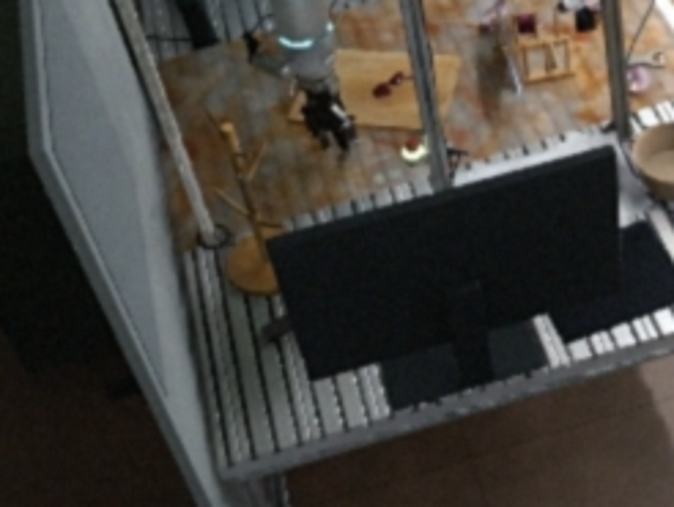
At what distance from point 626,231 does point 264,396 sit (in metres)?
0.72

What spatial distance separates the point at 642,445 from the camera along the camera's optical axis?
2.94m

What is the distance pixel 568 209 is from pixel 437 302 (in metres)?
0.26

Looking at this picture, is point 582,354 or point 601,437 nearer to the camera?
point 582,354

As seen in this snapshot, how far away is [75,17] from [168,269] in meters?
0.52

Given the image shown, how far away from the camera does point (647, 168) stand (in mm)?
2478

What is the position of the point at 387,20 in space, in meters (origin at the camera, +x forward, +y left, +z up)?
(2.935, -0.114, 0.527)

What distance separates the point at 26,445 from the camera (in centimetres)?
328.0

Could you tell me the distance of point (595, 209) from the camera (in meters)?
1.99

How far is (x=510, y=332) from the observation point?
2270 mm

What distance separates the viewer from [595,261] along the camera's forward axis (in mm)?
2078

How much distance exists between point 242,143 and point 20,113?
602 millimetres

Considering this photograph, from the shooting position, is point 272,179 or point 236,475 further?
point 272,179

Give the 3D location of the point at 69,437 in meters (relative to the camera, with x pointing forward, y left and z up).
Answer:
(3.272, 0.641, -0.441)

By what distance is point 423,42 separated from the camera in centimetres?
209.1

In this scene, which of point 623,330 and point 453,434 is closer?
point 623,330

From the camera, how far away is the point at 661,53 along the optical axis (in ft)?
8.82
